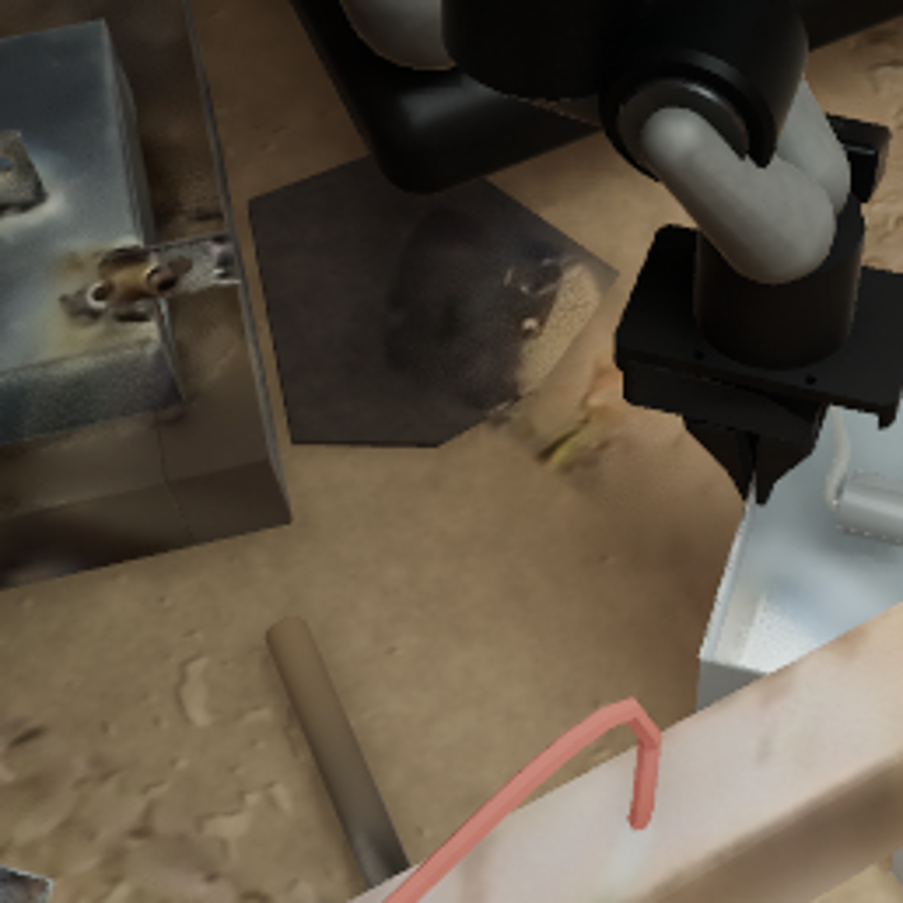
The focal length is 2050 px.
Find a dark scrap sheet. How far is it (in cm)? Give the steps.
Position in the image: (407, 320)
Edges: (269, 326), (608, 262)
Apparent span = √((608 - 269)² + (326 - 262)²) = 345 px
Real span ≈ 16.8 cm
Distance from the camera = focal length × real span / apparent span = 2050 × 16.8 / 345 = 99.8 cm
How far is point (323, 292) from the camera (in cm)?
100.5
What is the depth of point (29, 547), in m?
0.903
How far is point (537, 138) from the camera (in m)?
0.973
